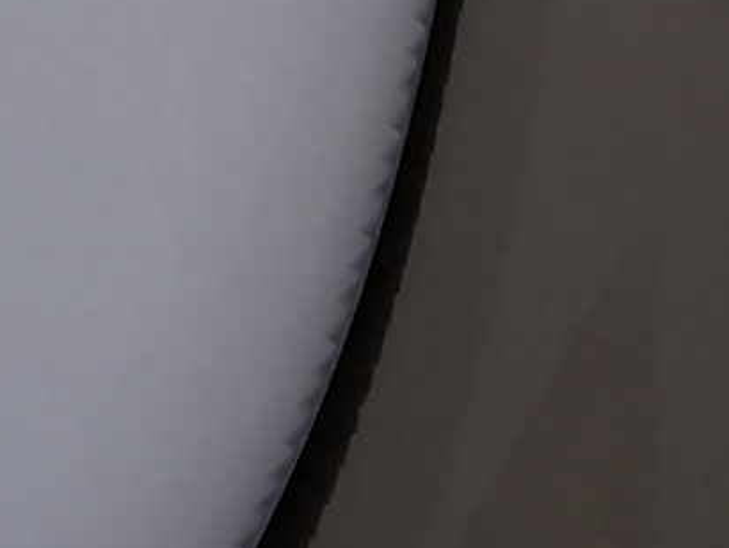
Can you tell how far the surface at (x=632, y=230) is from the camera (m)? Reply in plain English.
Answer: The surface at (x=632, y=230) has a depth from the camera of 0.290 meters.
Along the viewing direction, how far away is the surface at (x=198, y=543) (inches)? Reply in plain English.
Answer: The surface at (x=198, y=543) is at a depth of 10.4 inches.
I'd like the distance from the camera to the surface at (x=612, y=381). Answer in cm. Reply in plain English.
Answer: In camera coordinates, the surface at (x=612, y=381) has a depth of 28.8 centimeters.
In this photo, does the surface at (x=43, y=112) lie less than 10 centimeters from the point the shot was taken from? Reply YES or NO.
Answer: NO
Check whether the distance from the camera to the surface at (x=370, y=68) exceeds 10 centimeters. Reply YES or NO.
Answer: YES
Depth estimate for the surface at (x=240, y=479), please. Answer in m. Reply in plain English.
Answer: In this image, the depth of the surface at (x=240, y=479) is roughly 0.267 meters.
